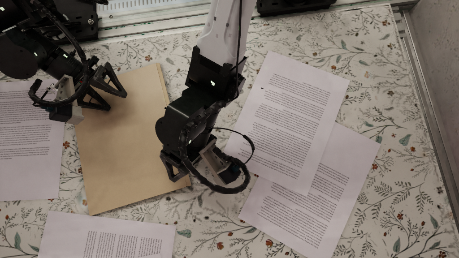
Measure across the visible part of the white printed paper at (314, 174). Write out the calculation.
True size ~ 29.7 cm
Endpoints: (281, 242), (340, 124)
Size in the image = sqrt((340 - 281)**2 + (242 - 124)**2) = 132 px
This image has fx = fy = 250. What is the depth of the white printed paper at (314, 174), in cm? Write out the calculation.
Distance from the camera = focal length * true size / size in the image = 250 * 29.7 / 132 = 56.2 cm
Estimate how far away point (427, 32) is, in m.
0.630
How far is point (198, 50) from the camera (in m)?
0.361
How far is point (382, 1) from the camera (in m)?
0.652
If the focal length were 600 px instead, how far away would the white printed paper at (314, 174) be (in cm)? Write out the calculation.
Distance from the camera = focal length * true size / size in the image = 600 * 29.7 / 132 = 135.0 cm
